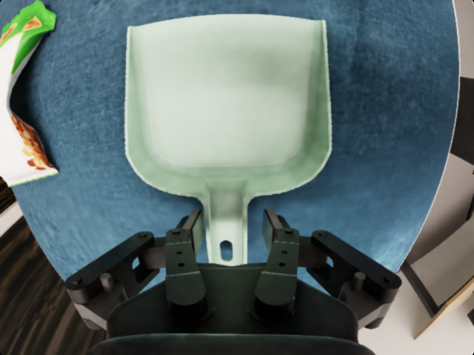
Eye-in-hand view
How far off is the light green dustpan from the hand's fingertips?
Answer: The light green dustpan is 6.9 cm away.
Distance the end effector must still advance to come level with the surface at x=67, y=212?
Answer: It's 3.2 cm.
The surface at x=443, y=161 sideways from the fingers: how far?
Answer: 26.1 cm right, approximately.
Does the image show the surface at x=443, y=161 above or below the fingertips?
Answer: In the image, the surface at x=443, y=161 is above the fingertips.
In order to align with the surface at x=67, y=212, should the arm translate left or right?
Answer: Going by the photo, left.
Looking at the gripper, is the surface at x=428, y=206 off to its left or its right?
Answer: Right for the surface at x=428, y=206.
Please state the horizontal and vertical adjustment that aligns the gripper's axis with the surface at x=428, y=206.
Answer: You'd move 26.4 cm right and 1.3 cm down.
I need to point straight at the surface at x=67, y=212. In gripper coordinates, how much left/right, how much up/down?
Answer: It's 19.8 cm left and 1.3 cm down.
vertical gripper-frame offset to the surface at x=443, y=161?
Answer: 5.1 cm up.
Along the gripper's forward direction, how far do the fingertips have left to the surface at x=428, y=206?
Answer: 3.4 cm more.
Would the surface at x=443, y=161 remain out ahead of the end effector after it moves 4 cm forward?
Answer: nope
